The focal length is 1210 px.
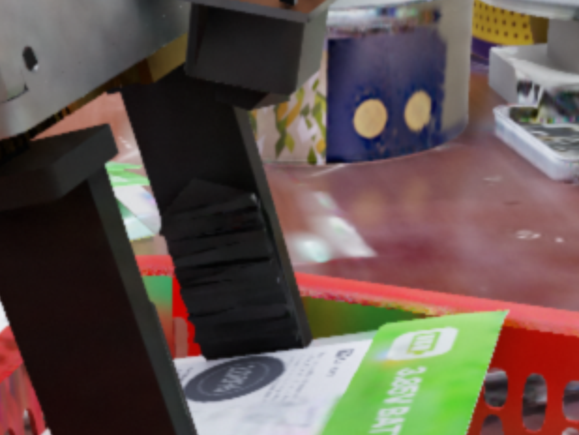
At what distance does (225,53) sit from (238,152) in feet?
0.20

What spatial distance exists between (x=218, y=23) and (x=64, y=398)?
0.270ft

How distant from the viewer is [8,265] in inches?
9.29

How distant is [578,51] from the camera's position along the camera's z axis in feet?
2.48

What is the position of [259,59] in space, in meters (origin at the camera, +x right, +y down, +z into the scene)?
(-0.006, -0.032, 0.240)

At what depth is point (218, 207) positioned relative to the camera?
303 millimetres

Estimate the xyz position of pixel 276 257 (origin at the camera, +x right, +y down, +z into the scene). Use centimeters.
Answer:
(-0.3, 1.0, 30.6)

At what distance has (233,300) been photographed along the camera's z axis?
12.26 inches

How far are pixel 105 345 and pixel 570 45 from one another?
585 millimetres

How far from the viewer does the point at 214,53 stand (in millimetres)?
243

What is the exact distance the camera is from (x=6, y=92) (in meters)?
0.19

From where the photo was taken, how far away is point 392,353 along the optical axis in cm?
28.9

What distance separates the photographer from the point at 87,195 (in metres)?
0.23

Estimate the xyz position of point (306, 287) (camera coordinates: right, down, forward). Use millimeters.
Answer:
(5, 20, 348)

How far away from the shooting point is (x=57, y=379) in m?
0.24

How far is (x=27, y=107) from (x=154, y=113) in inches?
4.27
